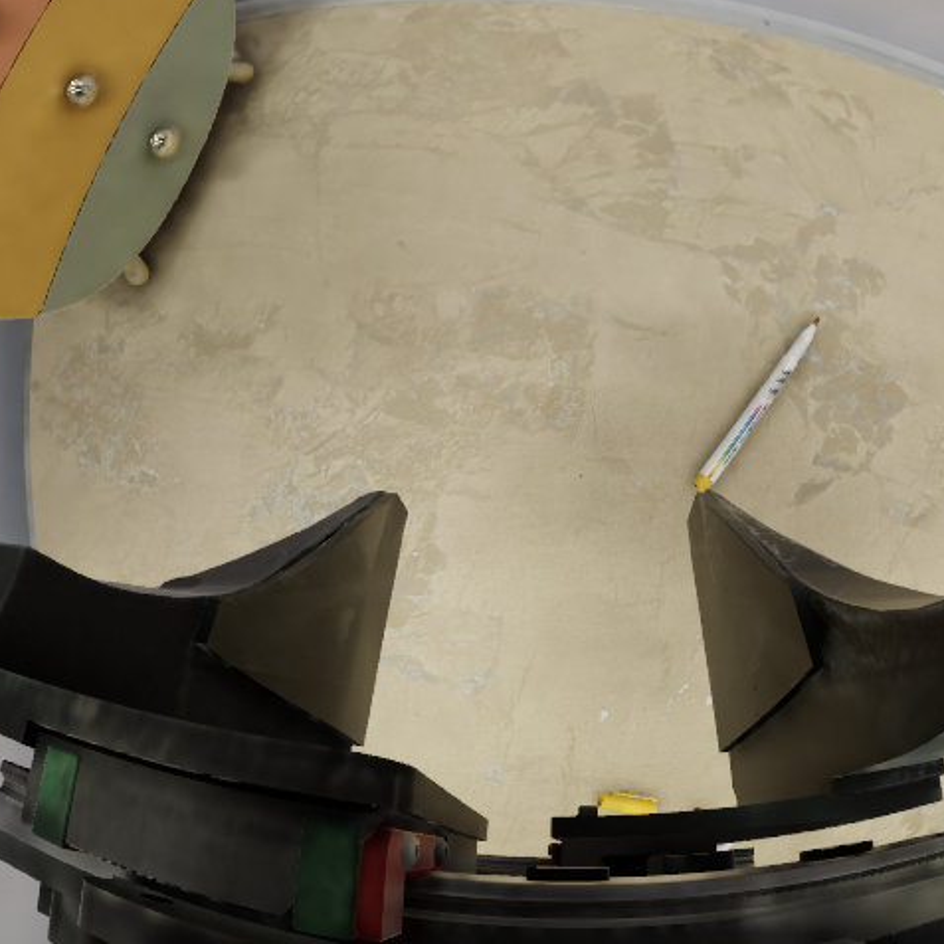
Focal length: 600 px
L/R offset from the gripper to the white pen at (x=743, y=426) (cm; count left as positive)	-11.7
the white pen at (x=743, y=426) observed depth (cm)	33.9
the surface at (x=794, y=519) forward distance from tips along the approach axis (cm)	10.8
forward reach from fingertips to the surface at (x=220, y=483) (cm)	10.0
